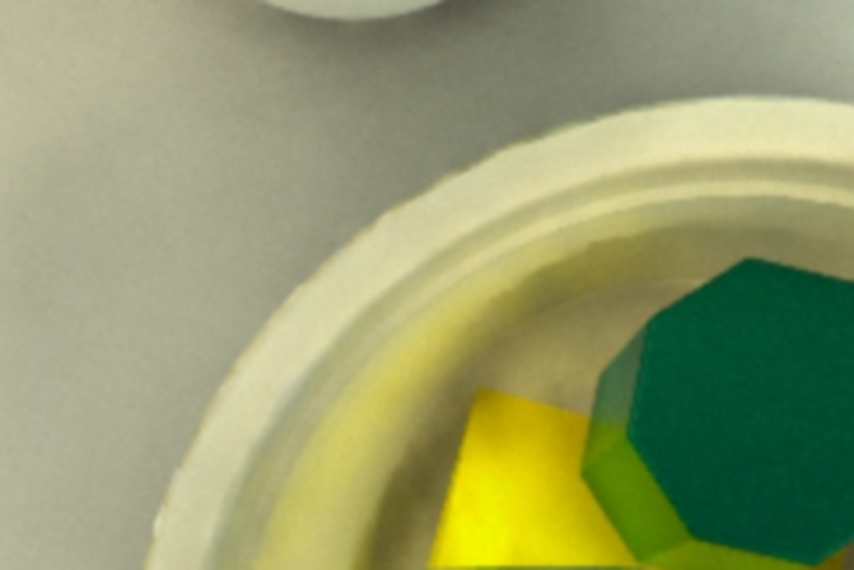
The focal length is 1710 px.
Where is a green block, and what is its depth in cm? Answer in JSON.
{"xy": [768, 389], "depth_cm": 21.9}
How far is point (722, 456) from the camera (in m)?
0.217
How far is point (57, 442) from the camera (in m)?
0.268
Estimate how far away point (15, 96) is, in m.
0.259
